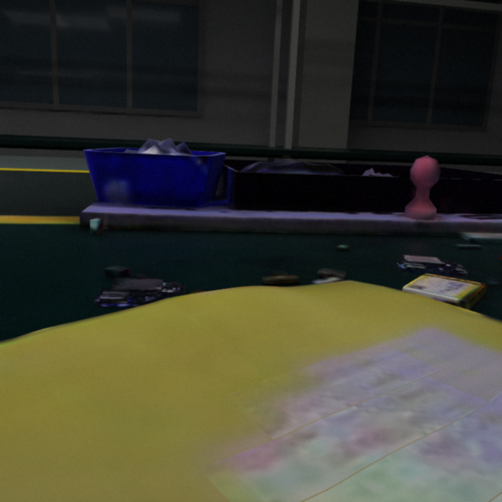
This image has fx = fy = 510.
(1) Tell me how long the blue dish at x=111, y=185 is, end to end. Measure in centimetres. Tell me briefly.
Solution: Approximately 10.3 centimetres.
(2) Determine whether the circuit board at x=455, y=268 or the blue dish at x=111, y=185 is closer to the camera. Answer in a sentence.
Solution: The circuit board is nearer the lens.
